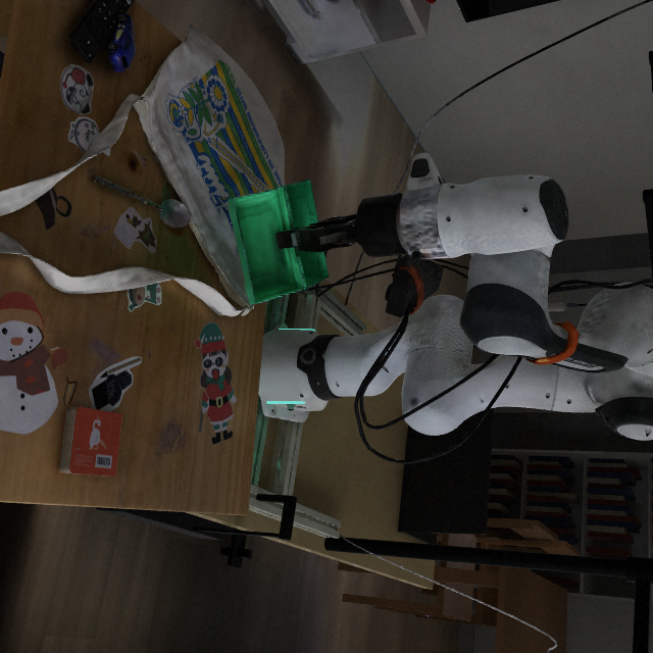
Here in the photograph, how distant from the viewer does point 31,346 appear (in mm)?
791

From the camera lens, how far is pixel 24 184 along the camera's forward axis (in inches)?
30.06

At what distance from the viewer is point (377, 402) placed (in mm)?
2039

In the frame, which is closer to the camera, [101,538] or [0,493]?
[0,493]

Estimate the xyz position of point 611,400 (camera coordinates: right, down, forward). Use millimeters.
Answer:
(430, 111, 1190)

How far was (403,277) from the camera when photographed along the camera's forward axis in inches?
36.73

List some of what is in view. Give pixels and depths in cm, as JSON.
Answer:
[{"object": "small red board book", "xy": [88, 443], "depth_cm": 83.0}, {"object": "silver spoon", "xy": [170, 213], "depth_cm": 99.5}, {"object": "white tote bag", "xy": [229, 126], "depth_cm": 111.5}, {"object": "green box", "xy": [252, 209], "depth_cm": 103.6}]

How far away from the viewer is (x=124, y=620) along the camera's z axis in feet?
7.336

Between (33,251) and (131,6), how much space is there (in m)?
0.350

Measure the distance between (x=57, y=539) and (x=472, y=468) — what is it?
1083 millimetres

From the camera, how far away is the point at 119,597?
2222 mm

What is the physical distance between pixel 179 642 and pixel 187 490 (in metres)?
1.660

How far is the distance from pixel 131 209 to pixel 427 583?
5.554 ft

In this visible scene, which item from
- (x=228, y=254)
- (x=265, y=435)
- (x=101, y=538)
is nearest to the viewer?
(x=228, y=254)

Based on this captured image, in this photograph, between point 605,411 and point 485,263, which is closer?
point 485,263

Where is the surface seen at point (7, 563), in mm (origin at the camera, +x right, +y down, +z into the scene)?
(-764, 568, 1892)

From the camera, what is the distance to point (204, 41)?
3.688ft

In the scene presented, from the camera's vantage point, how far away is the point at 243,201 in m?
1.006
